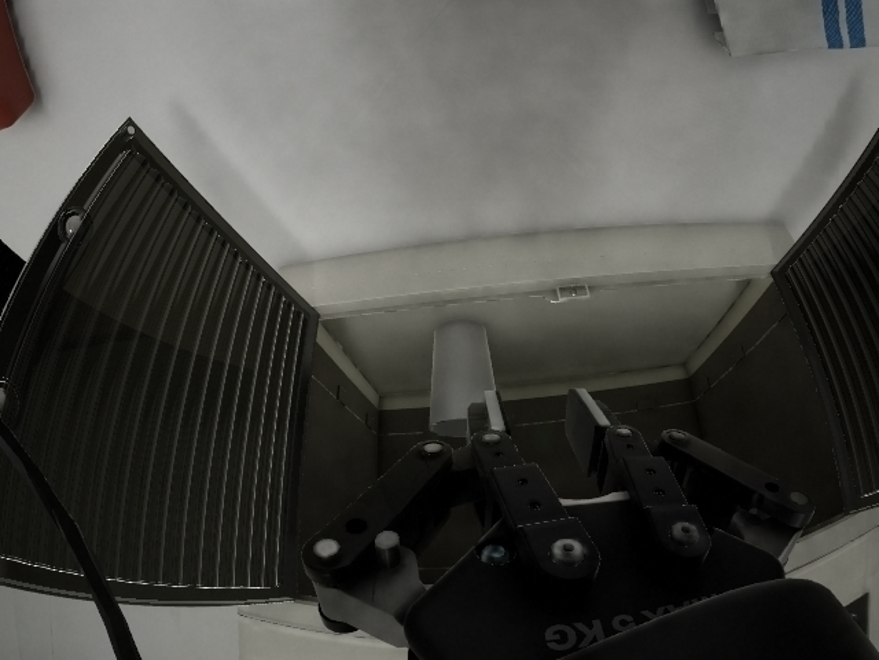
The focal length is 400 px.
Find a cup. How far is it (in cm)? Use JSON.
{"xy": [453, 380], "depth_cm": 34.9}
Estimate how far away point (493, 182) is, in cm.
24.9
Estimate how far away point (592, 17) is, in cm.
14.7
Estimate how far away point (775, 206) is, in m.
0.246
